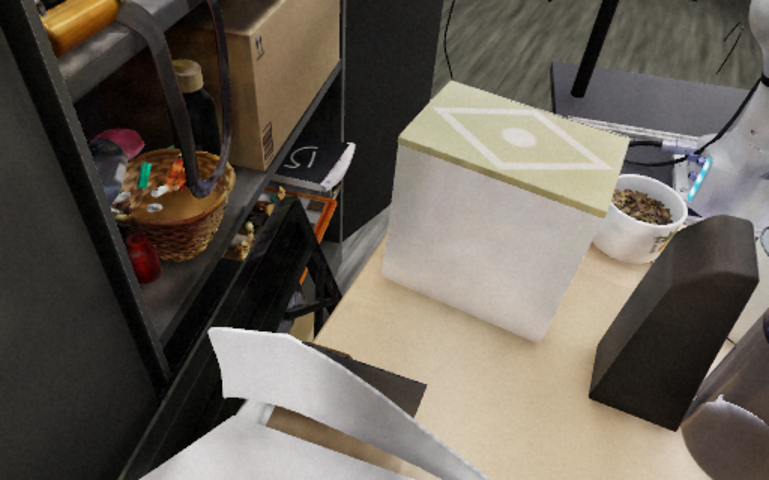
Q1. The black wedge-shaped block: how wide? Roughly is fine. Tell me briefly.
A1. I'd say 8 centimetres.

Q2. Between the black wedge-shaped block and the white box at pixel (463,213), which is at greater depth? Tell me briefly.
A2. The white box is farther.

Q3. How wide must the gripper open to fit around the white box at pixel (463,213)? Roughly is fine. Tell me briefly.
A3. I'd put it at 16 centimetres.

